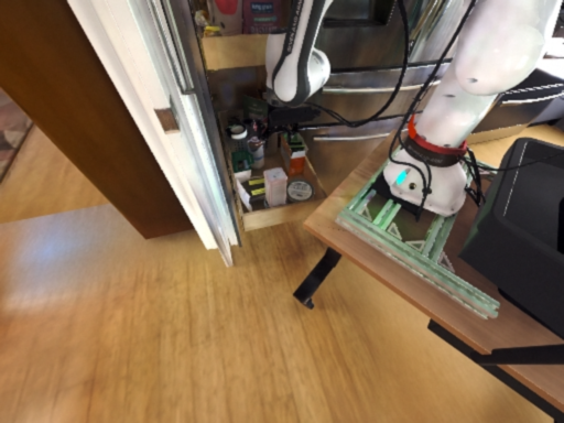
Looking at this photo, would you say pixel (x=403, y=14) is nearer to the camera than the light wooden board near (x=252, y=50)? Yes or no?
Yes.
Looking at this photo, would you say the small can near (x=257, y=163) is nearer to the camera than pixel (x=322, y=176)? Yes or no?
Yes.
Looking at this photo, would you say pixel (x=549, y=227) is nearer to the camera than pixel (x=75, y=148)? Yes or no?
Yes.
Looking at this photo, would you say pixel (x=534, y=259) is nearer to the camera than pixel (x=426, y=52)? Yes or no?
Yes.
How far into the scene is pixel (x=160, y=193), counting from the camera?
The camera is 1099 mm from pixel (x=160, y=193).
